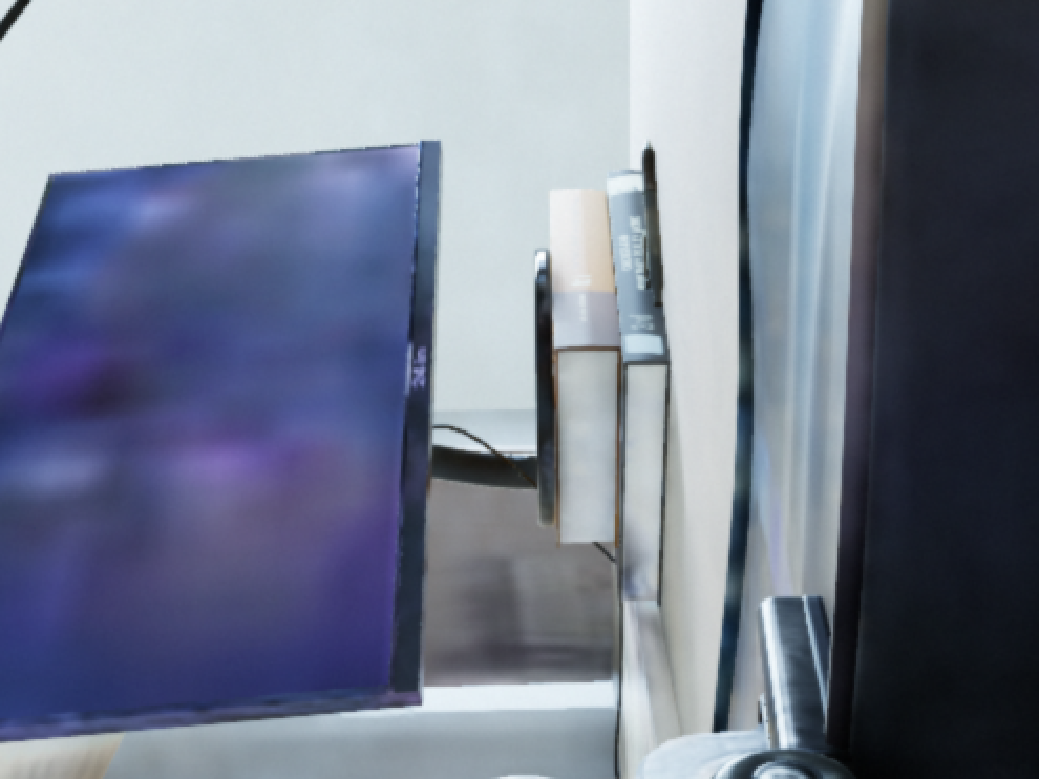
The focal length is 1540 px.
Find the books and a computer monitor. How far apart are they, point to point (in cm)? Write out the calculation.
Books: at (649, 471), depth ≈ 102.0 cm
Computer monitor: at (284, 465), depth ≈ 102.7 cm
Offset in the image plane ≈ 24.4 cm
Depth offset = 102.7 - 102.0 = 0.7 cm
Total distance = √(offset in the image plane² + depth offset²) = √(24.4² + 0.7²) = 24.4 cm
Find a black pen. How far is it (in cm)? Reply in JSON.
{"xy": [651, 202], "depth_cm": 105.0}
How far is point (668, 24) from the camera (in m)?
0.951
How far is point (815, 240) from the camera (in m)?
0.190
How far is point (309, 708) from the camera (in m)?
0.903
